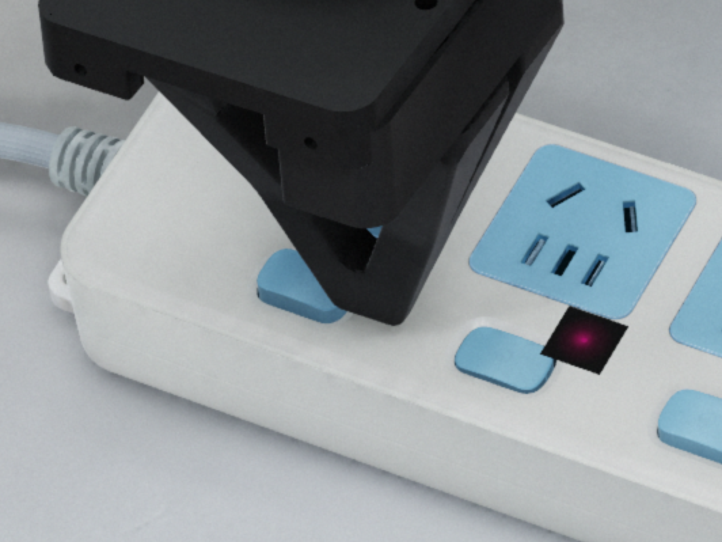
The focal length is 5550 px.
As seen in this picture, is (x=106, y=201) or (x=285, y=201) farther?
(x=106, y=201)

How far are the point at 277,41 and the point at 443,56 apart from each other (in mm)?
30

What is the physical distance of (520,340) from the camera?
40.61 inches

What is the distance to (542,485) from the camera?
102.7cm

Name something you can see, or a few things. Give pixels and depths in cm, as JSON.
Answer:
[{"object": "white power strip", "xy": [676, 398], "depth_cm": 101.7}]

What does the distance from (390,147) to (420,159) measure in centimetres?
1.7

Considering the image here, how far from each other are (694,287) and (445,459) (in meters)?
0.056

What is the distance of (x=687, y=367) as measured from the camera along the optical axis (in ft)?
3.360

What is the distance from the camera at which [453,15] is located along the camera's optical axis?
944mm

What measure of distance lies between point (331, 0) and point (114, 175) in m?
0.133

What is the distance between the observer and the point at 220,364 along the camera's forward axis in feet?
3.442

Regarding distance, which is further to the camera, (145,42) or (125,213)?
(125,213)

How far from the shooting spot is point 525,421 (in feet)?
3.346

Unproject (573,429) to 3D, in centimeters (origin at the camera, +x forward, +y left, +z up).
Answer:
(101.8, -3.9, -2.9)

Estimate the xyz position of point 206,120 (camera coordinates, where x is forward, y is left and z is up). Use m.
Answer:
(0.996, 0.028, 0.027)

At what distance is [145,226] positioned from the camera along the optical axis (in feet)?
3.470

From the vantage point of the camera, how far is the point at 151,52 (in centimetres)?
93.7
